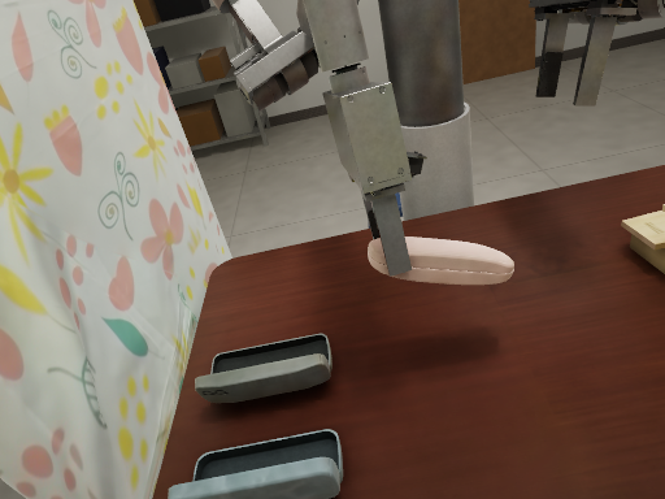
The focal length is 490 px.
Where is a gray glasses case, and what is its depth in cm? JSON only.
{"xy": [294, 355], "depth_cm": 66.1}
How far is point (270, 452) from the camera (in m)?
0.55
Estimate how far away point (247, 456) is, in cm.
55.0
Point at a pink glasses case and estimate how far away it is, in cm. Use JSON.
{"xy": [453, 261], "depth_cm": 50.6}
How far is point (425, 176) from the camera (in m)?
0.97
